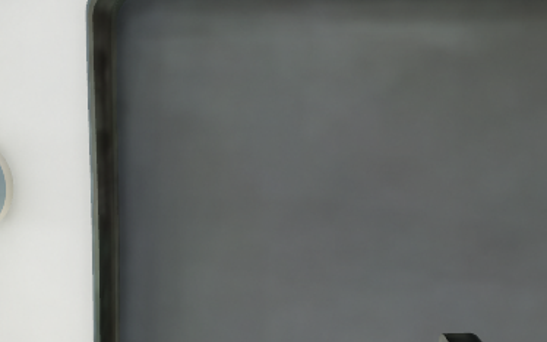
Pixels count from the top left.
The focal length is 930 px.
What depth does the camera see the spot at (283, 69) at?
0.500m.
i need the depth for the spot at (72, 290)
0.568m.
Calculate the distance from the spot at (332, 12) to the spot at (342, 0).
0.008m.
